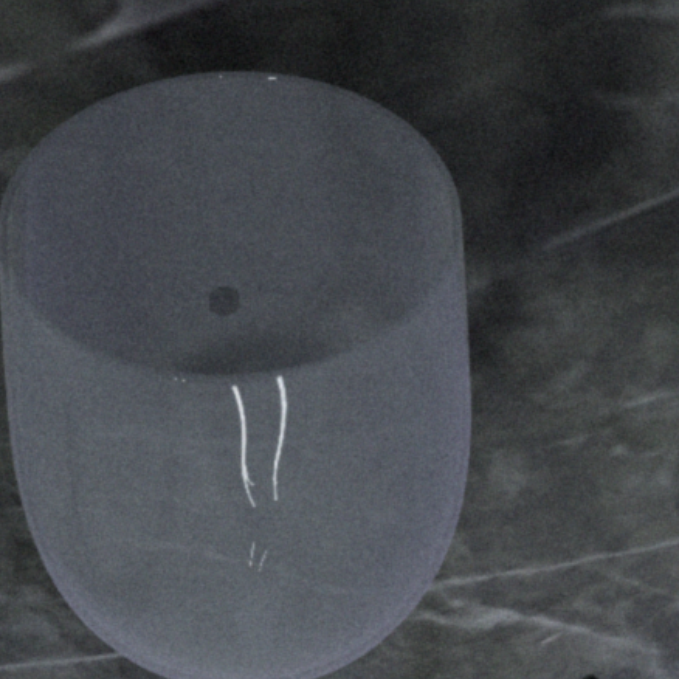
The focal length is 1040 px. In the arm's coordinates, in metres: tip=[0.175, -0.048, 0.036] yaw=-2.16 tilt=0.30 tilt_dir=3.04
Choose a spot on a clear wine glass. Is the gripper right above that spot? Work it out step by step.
Clear wine glass: at (255, 496)
Going straight down, the gripper lands at: (248, 593)
Gap right in the image ~ 0.002 m
Gap up in the image ~ 0.021 m
Image right, in the arm's axes = (cos(yaw), sin(yaw)) = (cos(-2.16), sin(-2.16)) = (-0.556, -0.831)
Image up, in the arm's axes = (-sin(yaw), cos(yaw)) = (0.831, -0.556)
Move = gap right * image right + gap up * image up = 0.002 * (-0.556, -0.831) + 0.021 * (0.831, -0.556) = (0.016, -0.013) m
Goal = tip + move = (0.175, -0.048) + (0.016, -0.013) = (0.191, -0.061) m
Length of the move = sqrt(0.016**2 + (-0.013)**2) = 0.021 m
Lined up (within 0.02 m)? 0.021 >= 0.02, so no
